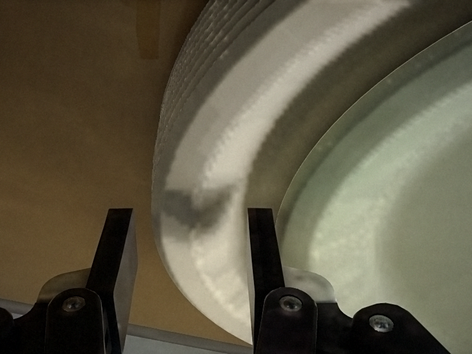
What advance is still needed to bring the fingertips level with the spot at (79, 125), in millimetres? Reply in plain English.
Moving straight along its axis, the tool tip reaches the level of the spot at (79, 125) after 44 mm.

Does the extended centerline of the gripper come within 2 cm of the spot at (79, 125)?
nope

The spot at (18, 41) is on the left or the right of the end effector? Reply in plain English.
With the gripper as reference, the spot at (18, 41) sits to the left.

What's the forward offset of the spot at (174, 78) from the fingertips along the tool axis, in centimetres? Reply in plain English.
Looking down the gripper's axis, the fingertips are behind the spot at (174, 78) by 0.9 cm.

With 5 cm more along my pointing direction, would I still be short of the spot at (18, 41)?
nope

